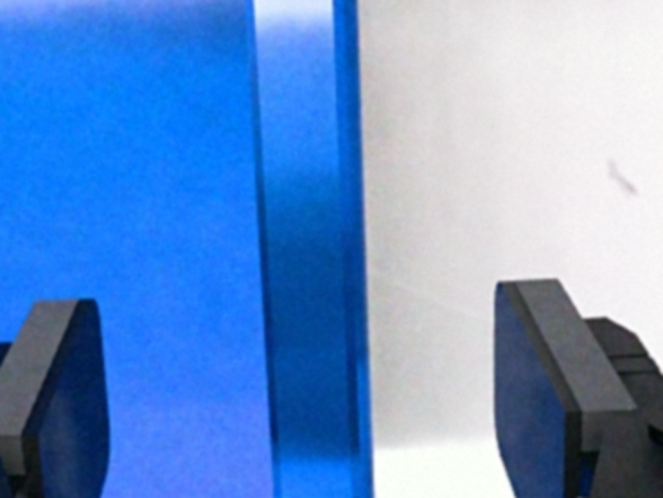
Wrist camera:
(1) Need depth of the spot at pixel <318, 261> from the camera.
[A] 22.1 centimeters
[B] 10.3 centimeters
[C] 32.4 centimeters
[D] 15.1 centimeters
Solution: D
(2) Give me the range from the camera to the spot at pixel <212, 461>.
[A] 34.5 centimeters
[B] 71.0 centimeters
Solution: A
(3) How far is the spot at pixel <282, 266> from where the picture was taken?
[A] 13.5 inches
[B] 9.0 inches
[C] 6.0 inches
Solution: C
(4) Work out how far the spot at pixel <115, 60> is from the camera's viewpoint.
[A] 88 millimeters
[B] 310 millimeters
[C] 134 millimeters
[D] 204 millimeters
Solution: B
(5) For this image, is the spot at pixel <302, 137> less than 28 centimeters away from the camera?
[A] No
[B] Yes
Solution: B
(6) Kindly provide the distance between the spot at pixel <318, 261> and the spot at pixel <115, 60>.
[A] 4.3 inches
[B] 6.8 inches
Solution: B
